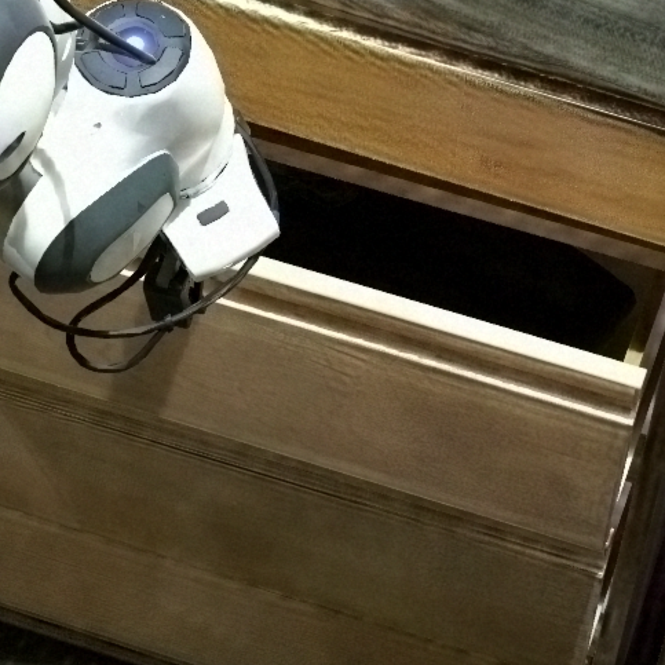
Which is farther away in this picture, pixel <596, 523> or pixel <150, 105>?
pixel <596, 523>
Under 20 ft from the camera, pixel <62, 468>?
yes
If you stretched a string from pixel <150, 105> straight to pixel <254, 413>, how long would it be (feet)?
1.9
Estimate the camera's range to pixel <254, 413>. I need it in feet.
6.5
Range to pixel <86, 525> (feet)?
7.4
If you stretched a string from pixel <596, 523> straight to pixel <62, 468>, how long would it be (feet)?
1.7
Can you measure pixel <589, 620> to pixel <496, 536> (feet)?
0.4
